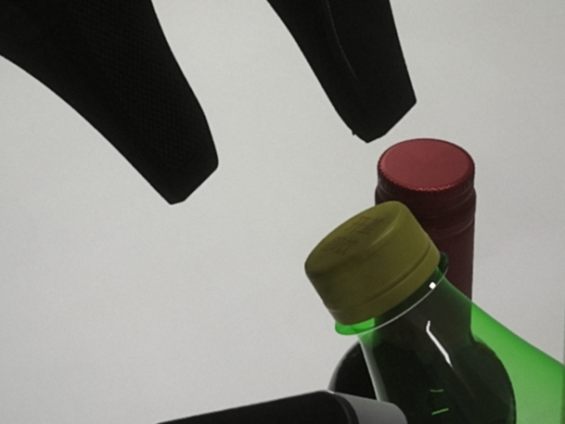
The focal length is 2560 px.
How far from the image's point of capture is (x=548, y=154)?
1.192 m

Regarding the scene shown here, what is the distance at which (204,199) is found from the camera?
3.829ft

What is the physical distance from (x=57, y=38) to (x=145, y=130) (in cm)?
3.4

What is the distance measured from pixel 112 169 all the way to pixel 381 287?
575 mm

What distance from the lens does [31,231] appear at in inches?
45.23

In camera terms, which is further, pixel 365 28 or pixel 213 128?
pixel 213 128

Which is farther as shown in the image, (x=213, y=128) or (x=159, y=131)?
(x=213, y=128)

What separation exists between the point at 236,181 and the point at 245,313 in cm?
10.1

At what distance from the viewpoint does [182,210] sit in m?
1.161

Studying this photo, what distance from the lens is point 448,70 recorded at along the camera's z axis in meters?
1.256

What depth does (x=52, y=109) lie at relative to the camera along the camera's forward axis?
4.043 feet

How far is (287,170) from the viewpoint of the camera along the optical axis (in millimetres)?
1186

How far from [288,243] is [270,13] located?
0.665 feet

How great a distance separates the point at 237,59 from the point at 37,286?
0.671 feet

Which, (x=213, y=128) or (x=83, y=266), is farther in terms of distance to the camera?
(x=213, y=128)

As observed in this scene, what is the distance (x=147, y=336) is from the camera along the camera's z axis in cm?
108.4

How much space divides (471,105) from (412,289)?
0.610 metres

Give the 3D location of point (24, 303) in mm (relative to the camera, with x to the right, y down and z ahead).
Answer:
(-111, 40, 1104)

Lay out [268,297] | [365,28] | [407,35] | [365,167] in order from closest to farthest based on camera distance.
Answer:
[365,28], [268,297], [365,167], [407,35]

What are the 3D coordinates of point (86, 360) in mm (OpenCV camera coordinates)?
(-82, 62, 1071)

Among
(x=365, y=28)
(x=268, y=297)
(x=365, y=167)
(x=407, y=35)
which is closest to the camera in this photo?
(x=365, y=28)

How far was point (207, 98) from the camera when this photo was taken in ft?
4.062

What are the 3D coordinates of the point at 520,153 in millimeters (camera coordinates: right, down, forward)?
(111, -27, 1194)
